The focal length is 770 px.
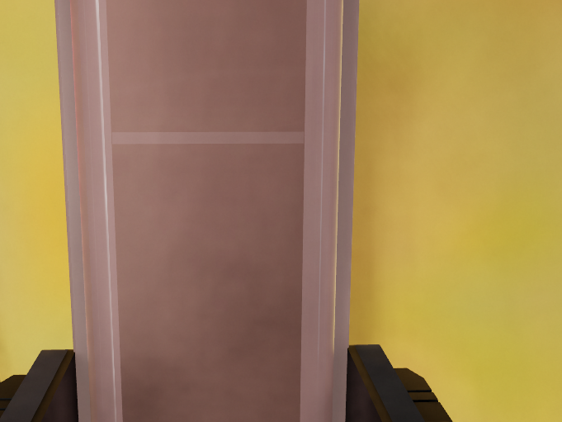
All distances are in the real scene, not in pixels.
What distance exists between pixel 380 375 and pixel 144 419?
0.04 metres

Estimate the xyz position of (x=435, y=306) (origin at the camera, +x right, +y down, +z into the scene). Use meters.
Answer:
(0.051, 0.032, 0.255)

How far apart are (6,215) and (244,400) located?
0.456ft

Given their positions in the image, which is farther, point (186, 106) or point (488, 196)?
point (488, 196)

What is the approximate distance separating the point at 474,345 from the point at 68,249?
162mm

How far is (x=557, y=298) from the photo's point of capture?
0.26 meters

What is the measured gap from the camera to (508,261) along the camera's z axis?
25.4cm

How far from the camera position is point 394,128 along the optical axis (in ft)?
0.80

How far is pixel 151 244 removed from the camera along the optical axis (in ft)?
0.40

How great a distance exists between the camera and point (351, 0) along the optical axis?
0.448 feet

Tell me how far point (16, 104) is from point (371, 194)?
0.11 meters

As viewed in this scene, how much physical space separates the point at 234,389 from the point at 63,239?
13.0 cm

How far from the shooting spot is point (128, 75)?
0.12m

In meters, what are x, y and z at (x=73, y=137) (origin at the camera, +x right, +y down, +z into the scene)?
(-0.037, -0.013, 0.137)

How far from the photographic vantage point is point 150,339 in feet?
0.41

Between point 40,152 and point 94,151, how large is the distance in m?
0.12

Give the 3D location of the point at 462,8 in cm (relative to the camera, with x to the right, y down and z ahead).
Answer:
(5.5, -6.1, 23.8)

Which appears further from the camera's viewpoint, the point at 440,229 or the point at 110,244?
the point at 440,229

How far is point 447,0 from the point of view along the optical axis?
23.7 cm

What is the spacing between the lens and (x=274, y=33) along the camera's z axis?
0.387 feet

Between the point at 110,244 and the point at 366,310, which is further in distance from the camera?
the point at 366,310
